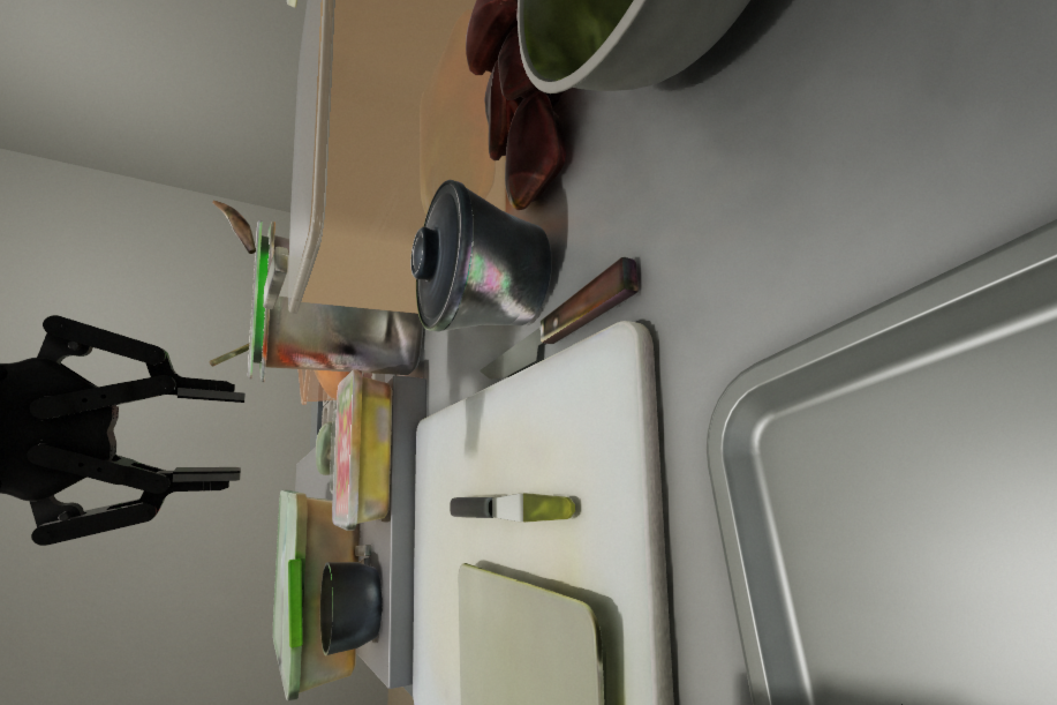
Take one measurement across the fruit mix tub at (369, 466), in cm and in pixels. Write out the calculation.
Physical span ≈ 15.4 cm
Edges: (373, 520), (377, 380)
Span in pixels = √((377 - 373)² + (520 - 380)²) = 140 px
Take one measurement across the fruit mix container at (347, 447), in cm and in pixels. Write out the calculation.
Physical span ≈ 17.4 cm
Edges: (344, 529), (350, 372)
Span in pixels = √((350 - 344)² + (529 - 372)²) = 157 px
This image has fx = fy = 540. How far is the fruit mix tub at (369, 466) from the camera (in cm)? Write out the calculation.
Distance from the camera = focal length × physical span / span in pixels = 540 × 15.4 / 140 = 59.4 cm
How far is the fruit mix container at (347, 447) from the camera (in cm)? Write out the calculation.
Distance from the camera = focal length × physical span / span in pixels = 540 × 17.4 / 157 = 59.8 cm
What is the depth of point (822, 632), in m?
0.196
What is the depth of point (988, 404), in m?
0.156
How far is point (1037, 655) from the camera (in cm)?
14.3
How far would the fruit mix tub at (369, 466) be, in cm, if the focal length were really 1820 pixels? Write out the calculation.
Distance from the camera = focal length × physical span / span in pixels = 1820 × 15.4 / 140 = 200.2 cm
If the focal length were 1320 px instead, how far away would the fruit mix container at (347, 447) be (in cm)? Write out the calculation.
Distance from the camera = focal length × physical span / span in pixels = 1320 × 17.4 / 157 = 146.3 cm
